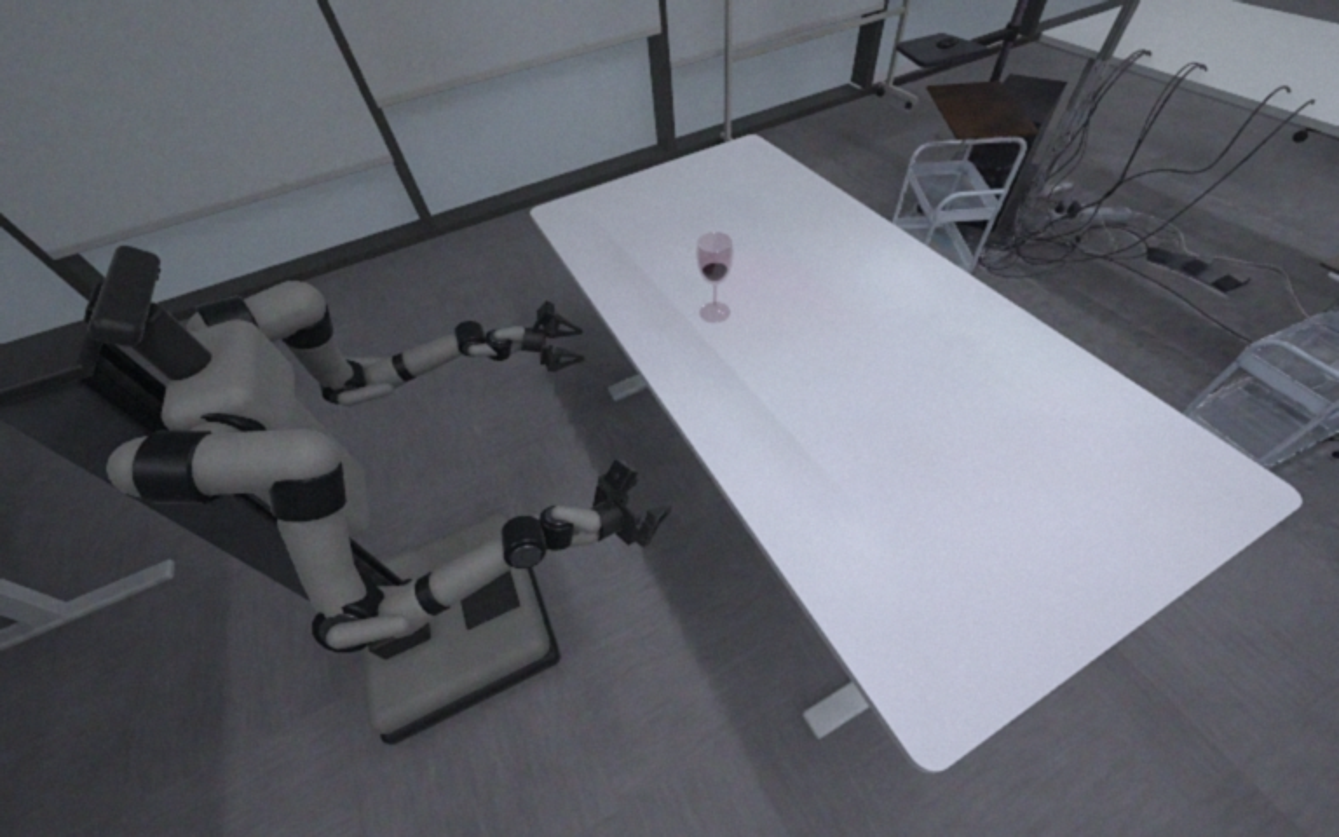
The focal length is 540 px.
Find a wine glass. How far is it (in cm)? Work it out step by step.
Pixel: (710, 257)
Edge pixels: (714, 232), (714, 322)
Size in pixels = 322 - 232 = 90 px
True size ≈ 20.4 cm
Distance from the camera = focal length · true size / size in pixels = 540 · 20.4 / 90 = 122.4 cm
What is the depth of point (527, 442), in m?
2.071
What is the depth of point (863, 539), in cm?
90.2
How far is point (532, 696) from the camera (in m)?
1.511
